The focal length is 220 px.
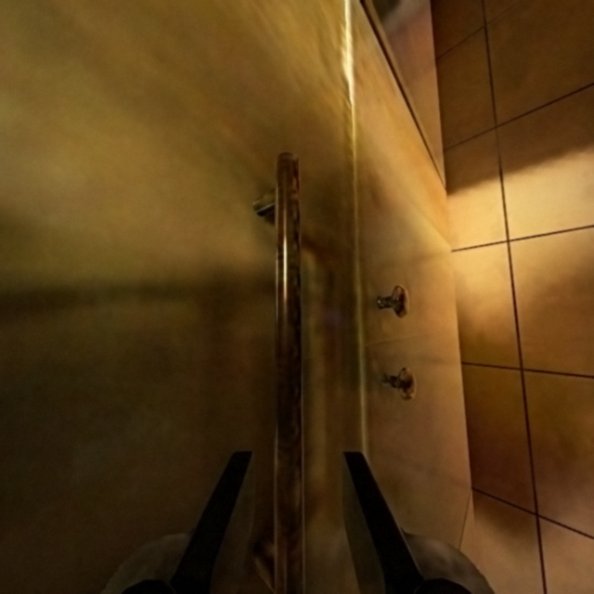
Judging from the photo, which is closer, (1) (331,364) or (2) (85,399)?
(2) (85,399)

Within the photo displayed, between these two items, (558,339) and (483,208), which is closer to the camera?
(558,339)

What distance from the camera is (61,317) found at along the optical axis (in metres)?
0.061

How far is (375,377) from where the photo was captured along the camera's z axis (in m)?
0.205

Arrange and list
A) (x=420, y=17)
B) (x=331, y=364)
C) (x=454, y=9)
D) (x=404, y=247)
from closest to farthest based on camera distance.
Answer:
(x=331, y=364), (x=404, y=247), (x=420, y=17), (x=454, y=9)

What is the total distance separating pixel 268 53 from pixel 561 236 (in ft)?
2.668

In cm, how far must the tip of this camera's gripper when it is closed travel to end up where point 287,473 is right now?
1.5

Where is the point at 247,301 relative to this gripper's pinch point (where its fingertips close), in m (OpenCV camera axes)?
(-0.024, -0.059, 0.034)

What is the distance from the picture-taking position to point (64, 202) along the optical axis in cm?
6.3

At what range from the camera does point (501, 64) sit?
66.2 cm

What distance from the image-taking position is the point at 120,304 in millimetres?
70

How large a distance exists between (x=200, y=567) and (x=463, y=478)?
68.5 centimetres

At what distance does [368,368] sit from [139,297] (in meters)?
0.181

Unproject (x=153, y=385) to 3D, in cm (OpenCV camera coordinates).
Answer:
(-5.0, 3.1, 7.5)

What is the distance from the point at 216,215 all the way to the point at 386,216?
226mm

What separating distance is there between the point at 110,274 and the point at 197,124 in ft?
0.244

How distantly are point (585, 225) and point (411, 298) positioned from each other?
613 millimetres

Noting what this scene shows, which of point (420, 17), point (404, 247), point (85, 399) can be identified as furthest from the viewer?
point (420, 17)

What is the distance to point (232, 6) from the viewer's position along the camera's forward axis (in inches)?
4.52

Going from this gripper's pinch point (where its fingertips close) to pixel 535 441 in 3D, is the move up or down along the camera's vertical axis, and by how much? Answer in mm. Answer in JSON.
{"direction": "down", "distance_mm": 311}

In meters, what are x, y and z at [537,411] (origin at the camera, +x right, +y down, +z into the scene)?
(0.622, 0.296, 0.561)

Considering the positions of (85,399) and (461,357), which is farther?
(461,357)

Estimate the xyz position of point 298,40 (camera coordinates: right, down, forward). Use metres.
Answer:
(0.001, -0.185, 0.157)

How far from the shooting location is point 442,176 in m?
0.599

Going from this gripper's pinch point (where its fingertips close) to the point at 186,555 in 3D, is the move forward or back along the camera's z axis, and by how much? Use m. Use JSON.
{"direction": "back", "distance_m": 0.033}

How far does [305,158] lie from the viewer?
0.151 meters

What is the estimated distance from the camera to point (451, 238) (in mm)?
716
